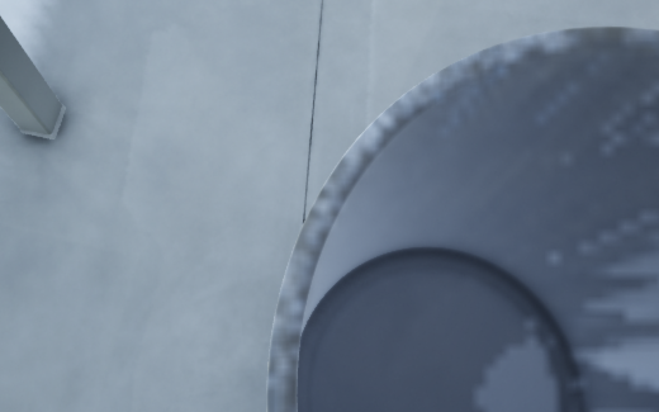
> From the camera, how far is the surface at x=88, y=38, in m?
0.448
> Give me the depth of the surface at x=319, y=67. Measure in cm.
46.3
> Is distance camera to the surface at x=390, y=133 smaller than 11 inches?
yes
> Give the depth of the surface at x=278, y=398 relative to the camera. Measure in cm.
15.6
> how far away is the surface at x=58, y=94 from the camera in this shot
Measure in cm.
43.3
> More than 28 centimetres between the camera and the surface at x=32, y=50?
yes
